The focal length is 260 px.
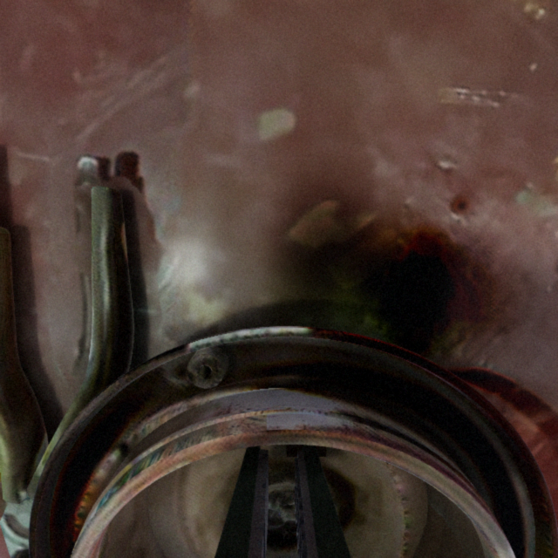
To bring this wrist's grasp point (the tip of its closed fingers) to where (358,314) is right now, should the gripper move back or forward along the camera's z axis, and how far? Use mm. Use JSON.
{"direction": "forward", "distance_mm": 19}

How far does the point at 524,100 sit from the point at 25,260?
0.683ft

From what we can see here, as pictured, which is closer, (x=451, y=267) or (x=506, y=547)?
(x=506, y=547)

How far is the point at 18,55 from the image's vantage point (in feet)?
0.32

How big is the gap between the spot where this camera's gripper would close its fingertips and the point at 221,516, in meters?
0.06

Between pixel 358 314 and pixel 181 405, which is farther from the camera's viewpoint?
pixel 358 314

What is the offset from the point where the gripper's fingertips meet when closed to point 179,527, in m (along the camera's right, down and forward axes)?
(-0.049, 0.046, 0.031)

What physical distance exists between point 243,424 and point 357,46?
0.13m

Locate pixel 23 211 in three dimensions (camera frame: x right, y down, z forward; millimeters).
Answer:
(-106, -28, 106)

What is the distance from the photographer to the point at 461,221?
10.3 cm

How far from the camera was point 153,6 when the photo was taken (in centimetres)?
9.3

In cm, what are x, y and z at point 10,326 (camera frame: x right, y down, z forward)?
(-11.2, 2.0, 10.7)

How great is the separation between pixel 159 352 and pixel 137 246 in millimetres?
47

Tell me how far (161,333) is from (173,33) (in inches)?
4.59

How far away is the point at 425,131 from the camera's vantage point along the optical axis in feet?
0.32

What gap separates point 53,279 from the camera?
110mm

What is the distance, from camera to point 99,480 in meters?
0.10

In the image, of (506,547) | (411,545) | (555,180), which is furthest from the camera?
(411,545)

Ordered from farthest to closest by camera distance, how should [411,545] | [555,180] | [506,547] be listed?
[411,545] > [555,180] > [506,547]

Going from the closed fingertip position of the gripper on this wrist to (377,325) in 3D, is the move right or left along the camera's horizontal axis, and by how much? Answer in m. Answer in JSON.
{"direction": "right", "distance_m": 0.041}

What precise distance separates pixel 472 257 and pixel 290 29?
4.41 inches

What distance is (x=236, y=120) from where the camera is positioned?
0.10 m

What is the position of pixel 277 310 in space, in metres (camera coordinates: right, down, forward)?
(-0.001, 0.014, 0.110)

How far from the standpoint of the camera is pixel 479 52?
0.09 meters

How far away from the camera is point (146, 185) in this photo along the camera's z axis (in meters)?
0.10

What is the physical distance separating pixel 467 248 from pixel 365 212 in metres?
0.04

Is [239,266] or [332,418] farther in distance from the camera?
[239,266]
